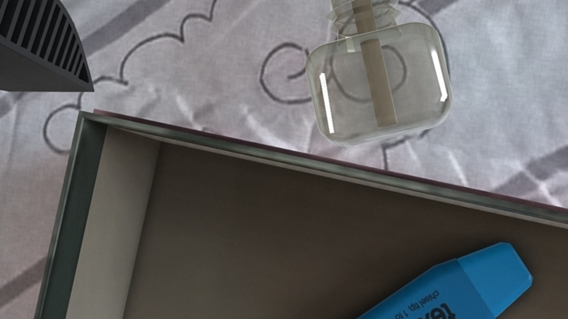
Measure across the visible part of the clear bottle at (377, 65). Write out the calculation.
Actual size ≈ 4.3 cm
Edge pixels: (308, 80), (442, 51)
Apparent size = √((442 − 308)² + (80 − 51)²) = 137 px
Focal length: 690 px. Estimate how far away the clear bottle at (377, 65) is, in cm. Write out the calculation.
Depth = focal length × actual size / apparent size = 690 × 4.3 / 137 = 21.7 cm
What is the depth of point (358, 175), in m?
0.182
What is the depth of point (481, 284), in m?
0.222
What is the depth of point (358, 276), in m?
0.239
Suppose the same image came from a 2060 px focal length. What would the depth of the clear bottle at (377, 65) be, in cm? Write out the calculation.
Depth = focal length × actual size / apparent size = 2060 × 4.3 / 137 = 64.7 cm
